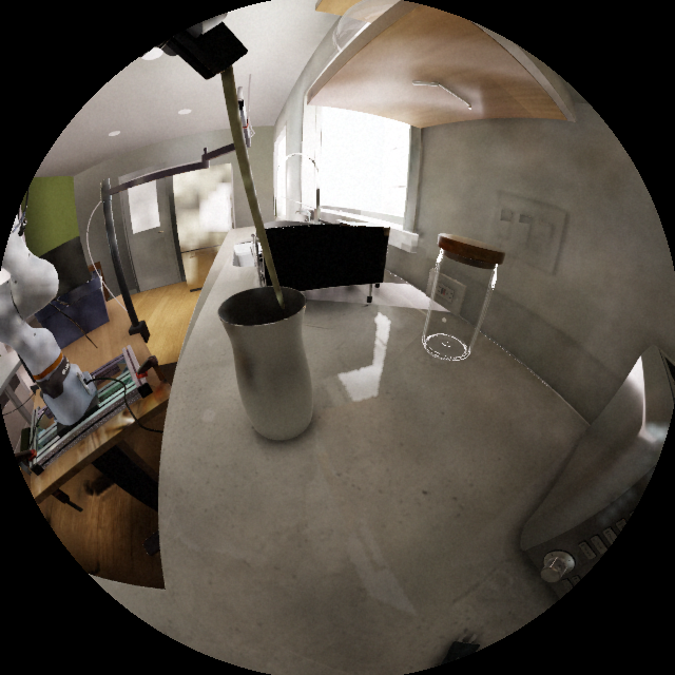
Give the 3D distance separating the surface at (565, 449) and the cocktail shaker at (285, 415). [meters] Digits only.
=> 0.413
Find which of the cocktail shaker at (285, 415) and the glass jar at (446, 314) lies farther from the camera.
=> glass jar
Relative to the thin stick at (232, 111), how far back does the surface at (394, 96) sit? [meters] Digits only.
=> 0.210
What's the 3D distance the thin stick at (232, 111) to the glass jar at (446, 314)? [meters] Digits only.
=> 0.378
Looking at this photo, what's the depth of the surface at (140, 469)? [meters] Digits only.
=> 0.460
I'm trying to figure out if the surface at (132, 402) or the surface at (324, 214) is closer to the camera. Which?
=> surface at (132, 402)
